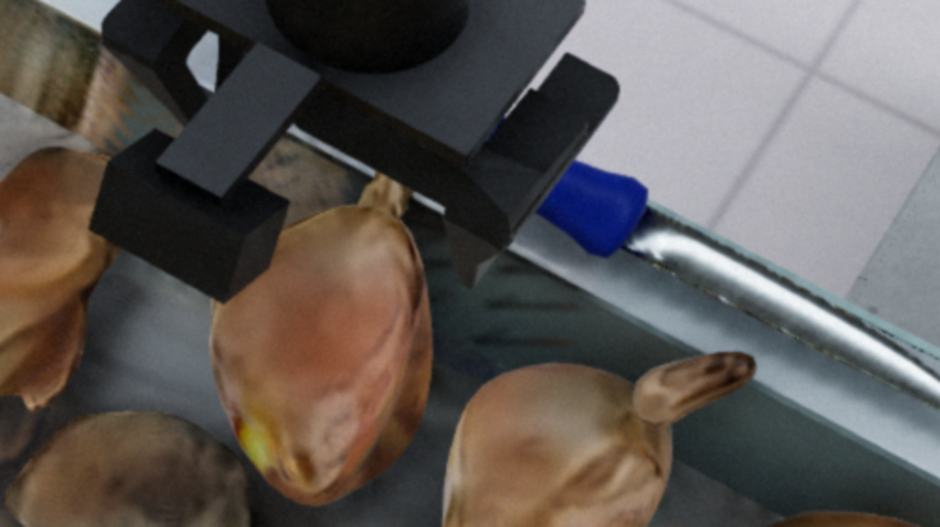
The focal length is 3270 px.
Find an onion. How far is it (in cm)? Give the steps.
Location: (532, 494)
Opposite edges: (474, 395), (649, 519)
Apparent size = √((649 − 474)² + (519 − 395)²) = 214 px
Actual size ≈ 6.7 cm
Distance from the camera = focal length × actual size / apparent size = 3270 × 6.7 / 214 = 102.4 cm
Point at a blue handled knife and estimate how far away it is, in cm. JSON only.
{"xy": [613, 226], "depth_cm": 102.7}
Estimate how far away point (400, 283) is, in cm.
101.4
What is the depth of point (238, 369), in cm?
101.2
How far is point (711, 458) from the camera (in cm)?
106.5
